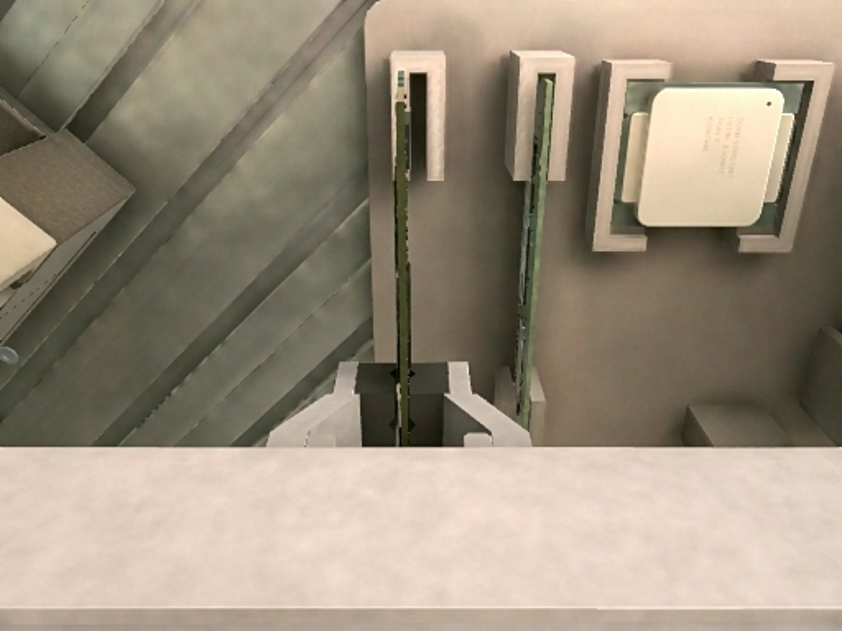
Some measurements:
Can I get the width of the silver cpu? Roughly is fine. 5 centimetres
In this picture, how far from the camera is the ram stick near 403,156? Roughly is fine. 14 centimetres
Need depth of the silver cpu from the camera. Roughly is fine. 21 centimetres
